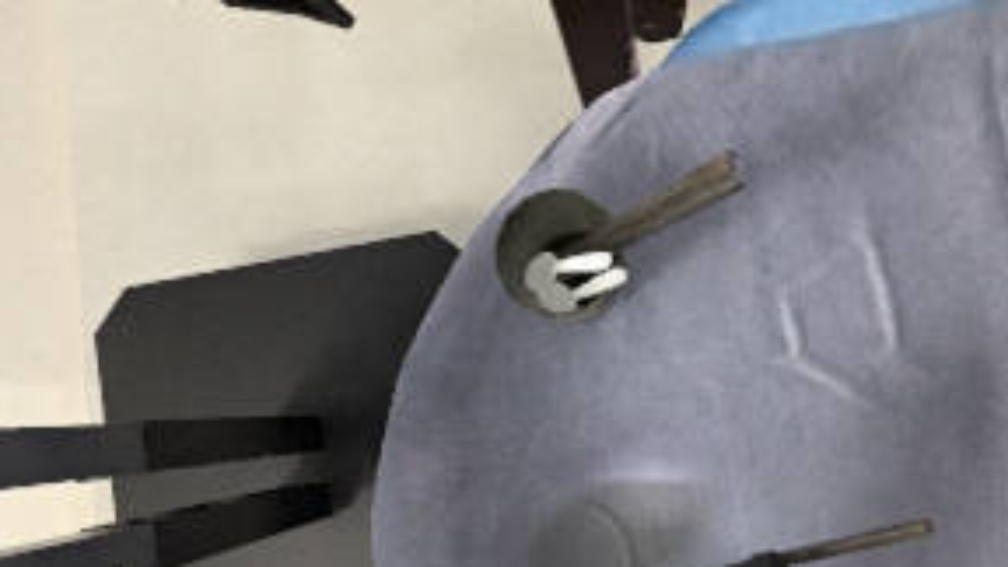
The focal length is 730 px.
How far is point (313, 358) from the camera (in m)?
1.04
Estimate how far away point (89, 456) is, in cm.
62.0
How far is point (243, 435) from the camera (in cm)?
84.1
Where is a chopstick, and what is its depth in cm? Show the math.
Pixel: (799, 554)
Endpoints: (777, 559), (933, 525)
Span in pixels = √((933 - 777)² + (559 - 525)²) = 160 px
Real span ≈ 7.5 cm
Distance = focal length × real span / span in pixels = 730 × 7.5 / 160 = 34.2 cm
